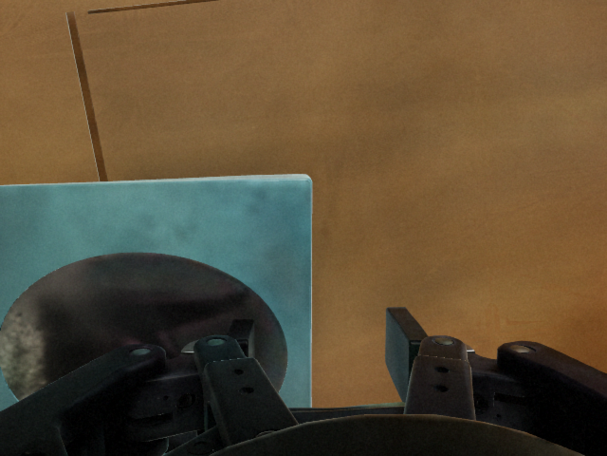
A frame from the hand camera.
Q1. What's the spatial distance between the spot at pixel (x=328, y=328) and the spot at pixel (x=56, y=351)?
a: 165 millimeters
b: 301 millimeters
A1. a

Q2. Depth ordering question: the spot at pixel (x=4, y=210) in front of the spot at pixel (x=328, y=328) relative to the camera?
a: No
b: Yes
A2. b

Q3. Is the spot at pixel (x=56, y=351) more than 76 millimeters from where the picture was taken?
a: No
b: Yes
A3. b

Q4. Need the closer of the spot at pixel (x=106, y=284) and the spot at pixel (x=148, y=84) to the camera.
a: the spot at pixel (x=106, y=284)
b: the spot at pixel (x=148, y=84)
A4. a

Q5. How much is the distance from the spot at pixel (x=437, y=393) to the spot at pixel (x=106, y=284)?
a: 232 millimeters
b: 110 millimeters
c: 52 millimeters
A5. b

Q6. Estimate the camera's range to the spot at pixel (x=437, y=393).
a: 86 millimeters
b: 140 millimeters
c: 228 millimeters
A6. a

